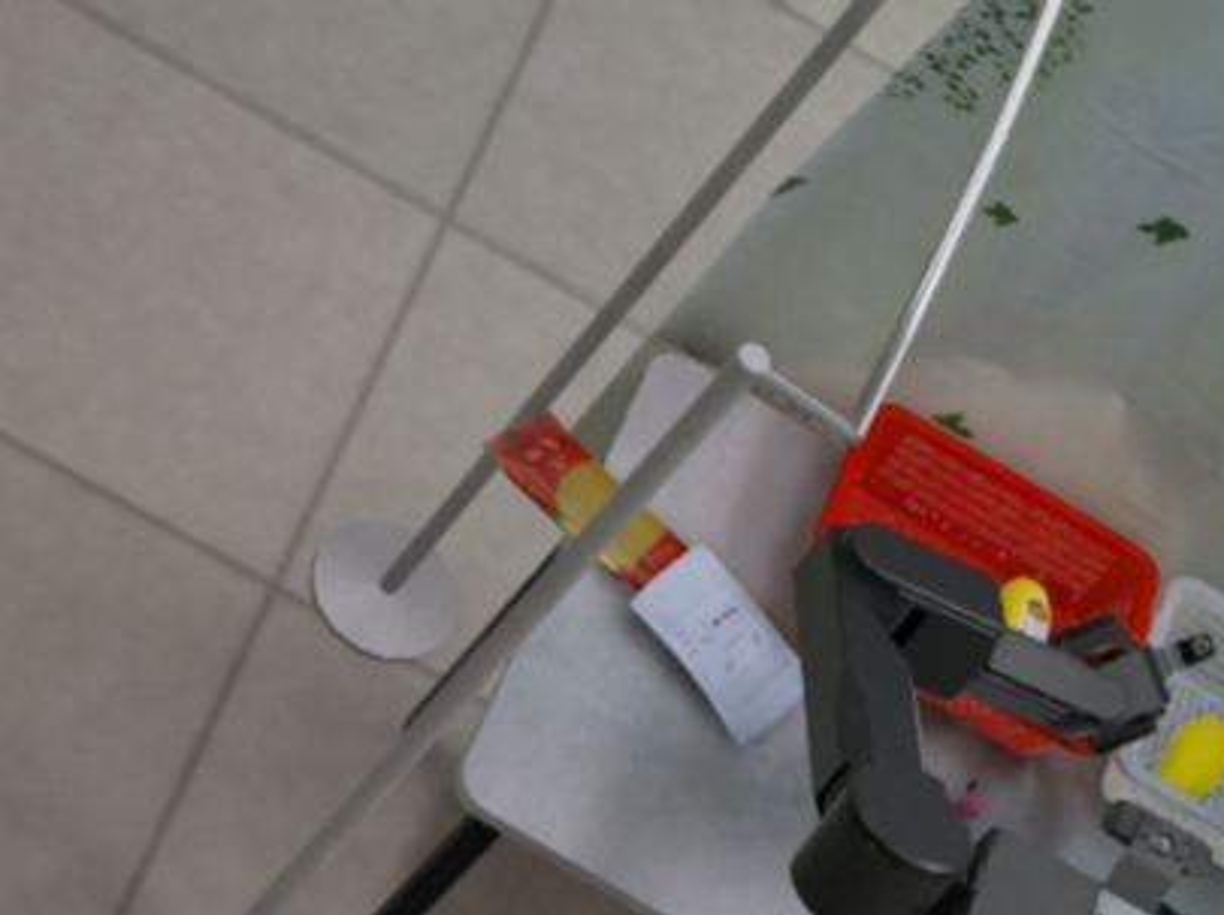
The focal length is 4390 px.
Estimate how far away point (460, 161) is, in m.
5.39
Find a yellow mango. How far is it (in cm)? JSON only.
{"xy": [1213, 747], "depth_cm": 443.0}
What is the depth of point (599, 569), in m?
4.26
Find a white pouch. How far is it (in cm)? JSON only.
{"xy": [699, 593], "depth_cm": 426.7}
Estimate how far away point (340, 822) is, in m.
3.63
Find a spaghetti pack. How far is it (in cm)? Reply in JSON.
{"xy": [539, 463], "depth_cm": 425.6}
